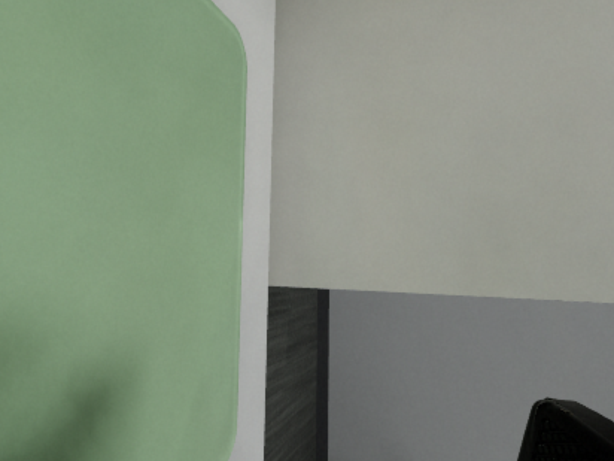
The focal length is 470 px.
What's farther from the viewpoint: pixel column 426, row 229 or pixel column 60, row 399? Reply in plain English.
Pixel column 426, row 229 is deeper.
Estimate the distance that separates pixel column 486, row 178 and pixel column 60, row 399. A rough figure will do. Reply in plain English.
Around 38 centimeters.
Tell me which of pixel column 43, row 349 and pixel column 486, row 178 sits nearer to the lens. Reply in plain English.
The closer one is pixel column 43, row 349.
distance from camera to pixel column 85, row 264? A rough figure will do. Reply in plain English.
22 centimeters or so.
